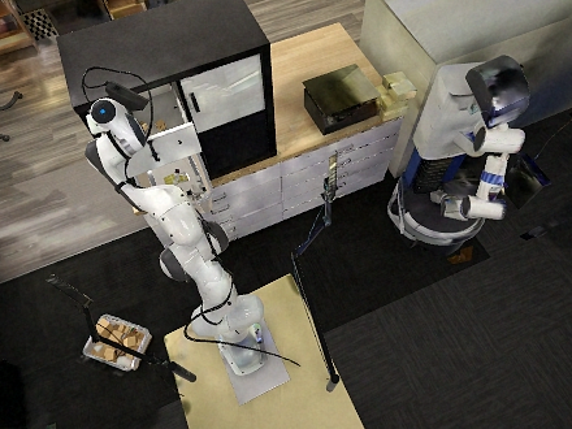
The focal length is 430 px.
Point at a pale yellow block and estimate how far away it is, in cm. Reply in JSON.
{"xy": [390, 82], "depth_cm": 233.9}
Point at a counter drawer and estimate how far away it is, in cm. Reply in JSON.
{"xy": [385, 156], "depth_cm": 276.0}
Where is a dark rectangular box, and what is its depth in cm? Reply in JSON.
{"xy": [333, 95], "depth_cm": 228.3}
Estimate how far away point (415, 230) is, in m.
2.609
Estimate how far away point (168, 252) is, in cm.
127.5
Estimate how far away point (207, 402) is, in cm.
169.2
